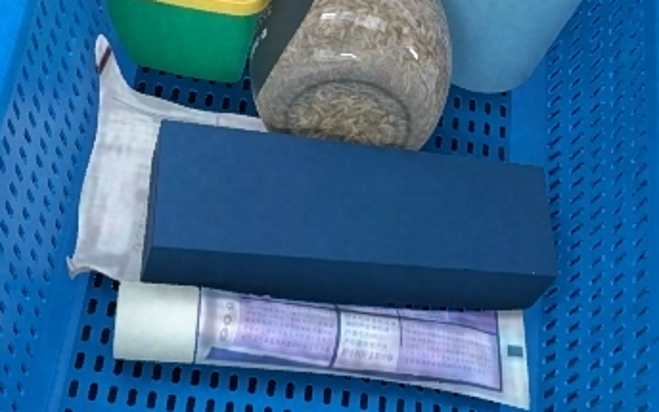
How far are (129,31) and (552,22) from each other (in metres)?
0.18

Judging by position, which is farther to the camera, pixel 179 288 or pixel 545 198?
pixel 545 198

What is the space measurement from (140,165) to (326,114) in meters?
0.08

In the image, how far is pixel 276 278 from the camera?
51.7 cm

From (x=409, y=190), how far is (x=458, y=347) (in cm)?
6.7

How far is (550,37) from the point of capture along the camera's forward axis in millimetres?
579

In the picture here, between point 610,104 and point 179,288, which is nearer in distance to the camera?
point 179,288

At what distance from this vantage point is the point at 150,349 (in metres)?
0.50

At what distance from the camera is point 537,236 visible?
532mm

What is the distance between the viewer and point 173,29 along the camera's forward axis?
0.56 meters

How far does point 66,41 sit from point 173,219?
0.282 ft

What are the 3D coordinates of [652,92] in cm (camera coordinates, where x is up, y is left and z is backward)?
(4.4, -12.6, -50.5)

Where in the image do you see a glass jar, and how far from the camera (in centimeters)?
(370,52), 51.0 centimeters

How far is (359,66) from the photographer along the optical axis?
20.04 inches

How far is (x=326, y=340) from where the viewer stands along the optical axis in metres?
0.51

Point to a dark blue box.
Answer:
(267, 192)

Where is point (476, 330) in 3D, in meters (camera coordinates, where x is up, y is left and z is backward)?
(-0.051, -0.060, -0.538)

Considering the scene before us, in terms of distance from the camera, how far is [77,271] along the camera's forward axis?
0.52 metres
